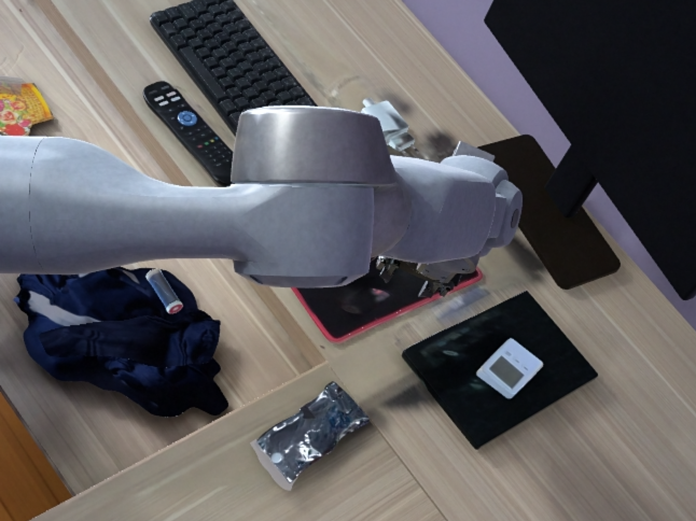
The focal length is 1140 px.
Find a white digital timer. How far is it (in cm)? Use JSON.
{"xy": [502, 363], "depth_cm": 138.7}
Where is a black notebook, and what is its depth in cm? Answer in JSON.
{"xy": [562, 372], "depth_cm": 142.2}
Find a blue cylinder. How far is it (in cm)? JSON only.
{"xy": [174, 300], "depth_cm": 137.3}
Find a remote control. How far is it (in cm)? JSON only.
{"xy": [210, 153], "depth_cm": 143.1}
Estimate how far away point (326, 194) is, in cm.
69.0
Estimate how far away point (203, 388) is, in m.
1.360
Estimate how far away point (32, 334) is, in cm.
131.8
